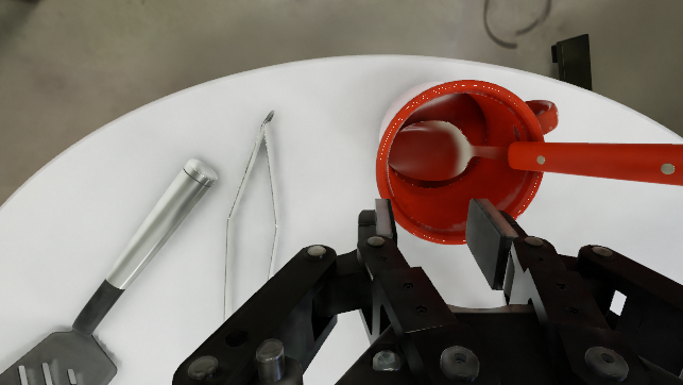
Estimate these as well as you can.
Prompt: Which way is the red spoon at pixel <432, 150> from the gripper, left or right?
Response: right

Prompt: Estimate the left/right move needed to align the gripper with the slotted spatula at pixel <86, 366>. Report lengths in inches.
Response: left: 10.6

Prompt: Quick one: is the spot at pixel <198, 90> leftward of the tool tip? Return a boolean.
Response: true

Prompt: According to the camera on the gripper, do we move up or down to point at the spot at pixel <480, 286>?
Response: down

Prompt: How far left or right of the fingertips is the spot at pixel <187, 172> in inches?
Response: left: 5.9

Prompt: For alignment with the spot at pixel <480, 286>, would you move the gripper left or right?
Response: right

Prompt: How far does the hand have to reach forward to get level with the slotted spatula in inches? Digits only.
Response: 4.2

Prompt: Along the tool's up/down axis, how far is the slotted spatula from the gripper's pointing line in inches?
Response: down: 7.6

